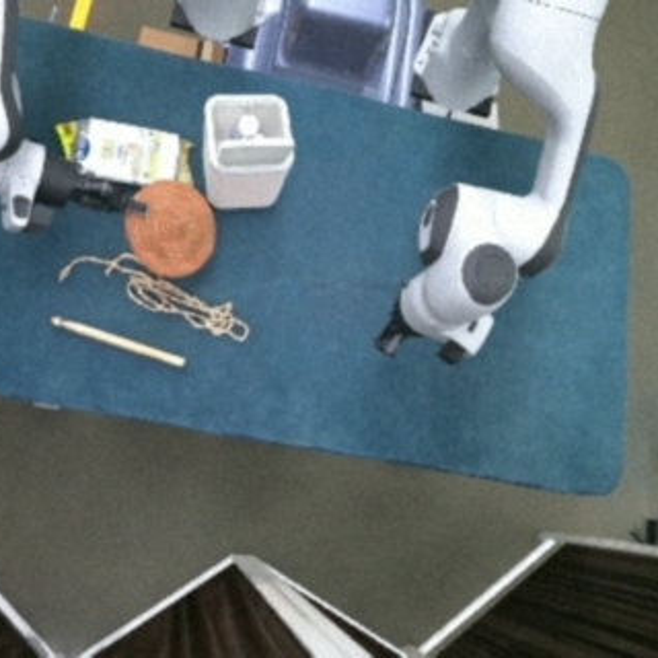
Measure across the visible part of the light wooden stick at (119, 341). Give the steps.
Real size ≈ 23.7 cm
Edge pixels: (51, 319), (184, 363)
Size in pixels = √((184 − 51)² + (363 − 319)²) = 140 px
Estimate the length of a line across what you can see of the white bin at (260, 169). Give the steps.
Real size ≈ 19.9 cm
Edge pixels: (248, 94), (248, 207)
Size in pixels = 207 − 94 = 113 px
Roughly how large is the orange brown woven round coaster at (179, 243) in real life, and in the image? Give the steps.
Real size ≈ 16.1 cm
Edge pixels: (170, 179), (170, 277)
Size in pixels = 277 − 179 = 98 px
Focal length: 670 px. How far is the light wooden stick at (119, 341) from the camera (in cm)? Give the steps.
Depth = focal length × real size / size in pixels = 670 × 23.7 / 140 = 113.4 cm
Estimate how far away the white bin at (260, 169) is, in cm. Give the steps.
Depth = focal length × real size / size in pixels = 670 × 19.9 / 113 = 118.0 cm
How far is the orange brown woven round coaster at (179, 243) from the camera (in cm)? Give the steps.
Depth = focal length × real size / size in pixels = 670 × 16.1 / 98 = 110.1 cm
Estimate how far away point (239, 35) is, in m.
1.330
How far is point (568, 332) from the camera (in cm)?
131.5
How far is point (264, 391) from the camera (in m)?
1.192
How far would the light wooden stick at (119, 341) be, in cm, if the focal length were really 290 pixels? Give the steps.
Depth = focal length × real size / size in pixels = 290 × 23.7 / 140 = 49.1 cm
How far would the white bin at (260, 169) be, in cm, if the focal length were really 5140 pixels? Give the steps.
Depth = focal length × real size / size in pixels = 5140 × 19.9 / 113 = 905.2 cm
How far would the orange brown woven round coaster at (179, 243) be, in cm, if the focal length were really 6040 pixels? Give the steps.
Depth = focal length × real size / size in pixels = 6040 × 16.1 / 98 = 992.3 cm
